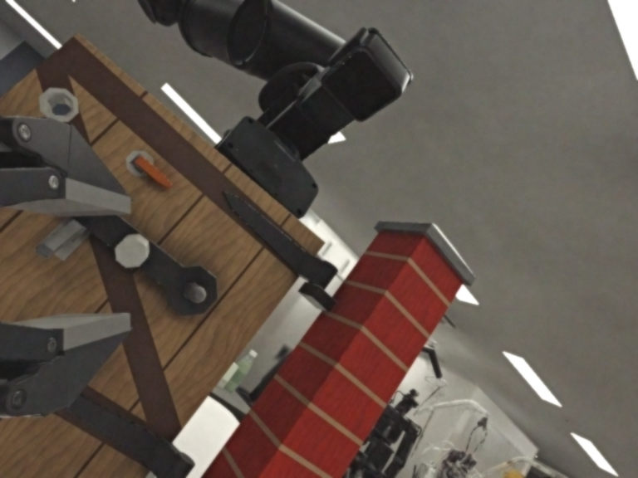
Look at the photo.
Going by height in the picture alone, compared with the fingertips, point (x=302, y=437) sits lower.
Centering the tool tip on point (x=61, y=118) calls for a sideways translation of 2 in left.
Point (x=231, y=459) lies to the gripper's right.
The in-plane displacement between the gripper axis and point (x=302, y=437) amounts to 3 in right and 3 in down.
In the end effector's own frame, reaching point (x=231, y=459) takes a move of 1 in right, 4 in down and 2 in forward.
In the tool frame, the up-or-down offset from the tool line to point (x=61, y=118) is 3 in up.
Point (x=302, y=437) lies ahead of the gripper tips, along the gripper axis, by 2 in.
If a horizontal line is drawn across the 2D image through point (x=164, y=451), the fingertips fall above it.
